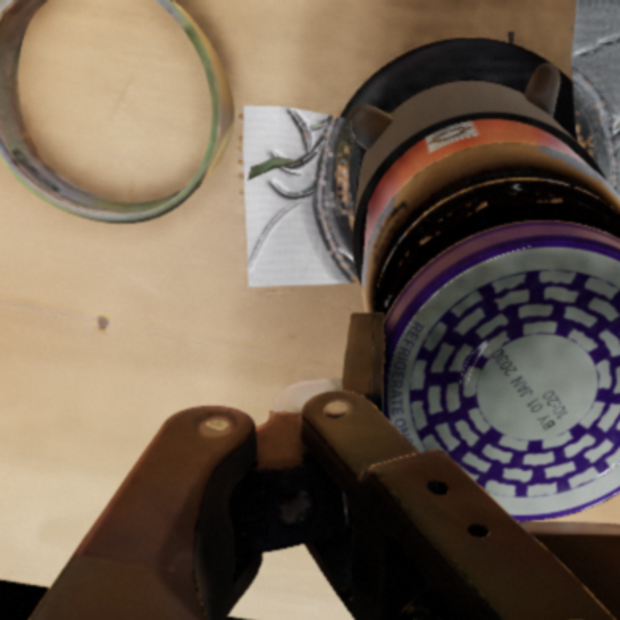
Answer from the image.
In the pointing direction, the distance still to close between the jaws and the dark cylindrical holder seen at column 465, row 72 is 12 centimeters.
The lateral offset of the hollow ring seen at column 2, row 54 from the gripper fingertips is 16 centimeters to the left.
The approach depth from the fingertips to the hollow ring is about 12 centimeters.
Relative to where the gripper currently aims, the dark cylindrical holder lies 0 centimeters to the left and 5 centimeters up.
